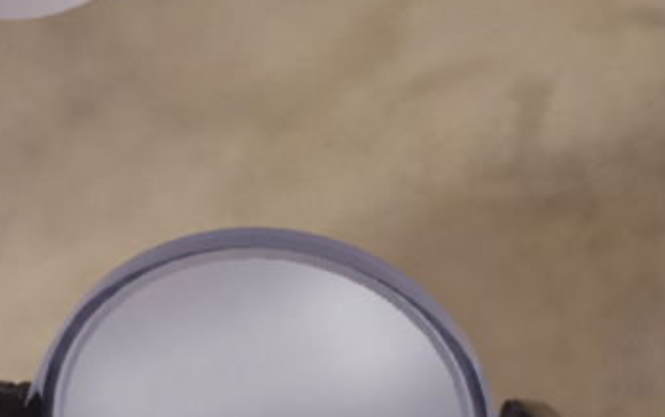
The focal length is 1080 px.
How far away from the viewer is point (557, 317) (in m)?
0.248

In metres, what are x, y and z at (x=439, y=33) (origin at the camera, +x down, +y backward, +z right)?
(-0.036, -0.228, 0.022)

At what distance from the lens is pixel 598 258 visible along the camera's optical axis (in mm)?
245

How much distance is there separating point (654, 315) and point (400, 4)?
0.299 feet

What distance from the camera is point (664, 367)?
0.253m

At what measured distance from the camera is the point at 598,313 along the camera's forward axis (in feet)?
0.816

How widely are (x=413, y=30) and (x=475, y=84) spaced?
18 millimetres

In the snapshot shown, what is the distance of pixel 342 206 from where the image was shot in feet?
0.781

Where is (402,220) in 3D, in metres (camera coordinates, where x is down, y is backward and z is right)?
(0.003, -0.240, 0.015)

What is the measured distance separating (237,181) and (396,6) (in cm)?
5.0

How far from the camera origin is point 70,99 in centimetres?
22.8

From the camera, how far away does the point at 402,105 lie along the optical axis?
0.232 m

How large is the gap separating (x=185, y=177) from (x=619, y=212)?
95mm

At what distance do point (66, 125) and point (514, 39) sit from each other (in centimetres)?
9.6

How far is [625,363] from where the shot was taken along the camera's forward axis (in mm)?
253

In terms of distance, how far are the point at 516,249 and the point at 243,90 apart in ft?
0.229

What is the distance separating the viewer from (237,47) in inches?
8.92

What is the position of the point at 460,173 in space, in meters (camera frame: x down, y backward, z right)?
(-0.008, -0.237, 0.028)
